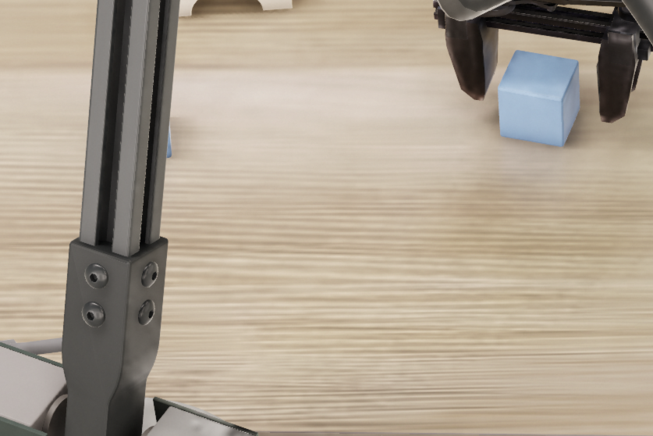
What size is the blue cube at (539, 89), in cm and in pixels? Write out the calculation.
Actual size ≈ 3.9 cm
Edge pixels: (531, 141), (546, 54)
Size in the image = √((546 - 531)² + (141 - 54)²) = 88 px
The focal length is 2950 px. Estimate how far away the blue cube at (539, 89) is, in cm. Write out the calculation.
Depth = focal length × actual size / size in the image = 2950 × 3.9 / 88 = 130.7 cm
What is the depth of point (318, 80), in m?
1.341
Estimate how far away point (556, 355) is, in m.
1.195
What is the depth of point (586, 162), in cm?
128.7
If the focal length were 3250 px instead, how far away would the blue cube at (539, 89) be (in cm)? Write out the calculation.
Depth = focal length × actual size / size in the image = 3250 × 3.9 / 88 = 144.0 cm
